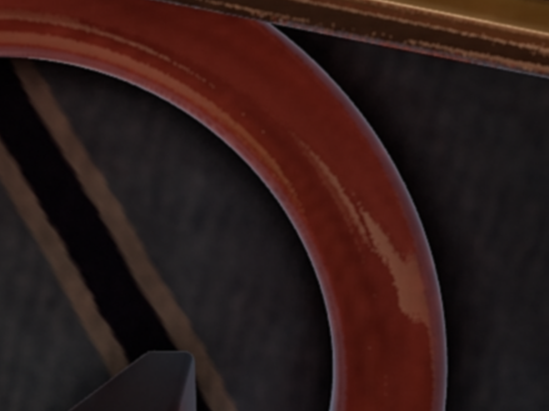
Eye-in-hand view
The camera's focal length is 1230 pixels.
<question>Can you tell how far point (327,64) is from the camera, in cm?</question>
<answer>Approximately 11.5 centimetres</answer>
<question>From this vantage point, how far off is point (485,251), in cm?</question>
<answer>Approximately 11.8 centimetres</answer>
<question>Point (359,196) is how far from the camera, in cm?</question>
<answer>Approximately 10.6 centimetres</answer>
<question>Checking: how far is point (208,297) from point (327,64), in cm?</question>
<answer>Approximately 2.5 centimetres</answer>
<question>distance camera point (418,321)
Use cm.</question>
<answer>Approximately 10.9 centimetres</answer>
